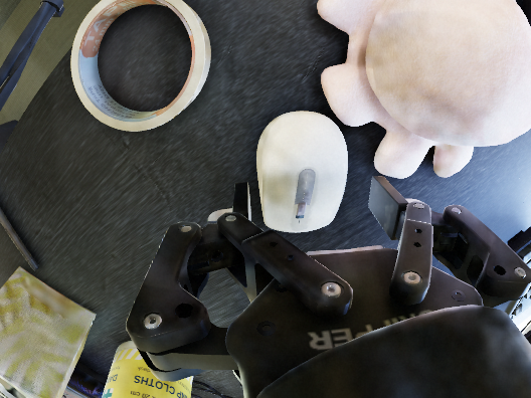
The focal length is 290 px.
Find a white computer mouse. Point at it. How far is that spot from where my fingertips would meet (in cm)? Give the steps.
Where the fingertips would meet: pixel (309, 188), depth ≈ 17.3 cm
White computer mouse: pixel (306, 187), depth ≈ 18.3 cm
Forward = object depth − fingertip depth = 18.3 − 17.3 = 1.0 cm
Right of the fingertips ≈ -0.1 cm
Down from the fingertips ≈ -0.1 cm
Straight-line distance = √(forward² + right² + down²) = √(1.0² + (-0.1)² + (-0.1)²) = 1.0 cm
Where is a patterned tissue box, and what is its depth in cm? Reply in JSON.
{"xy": [24, 317], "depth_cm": 20.1}
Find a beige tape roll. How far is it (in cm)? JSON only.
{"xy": [81, 81], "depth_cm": 14.8}
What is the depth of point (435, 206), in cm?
23.8
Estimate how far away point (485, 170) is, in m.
0.225
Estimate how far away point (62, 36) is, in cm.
70.8
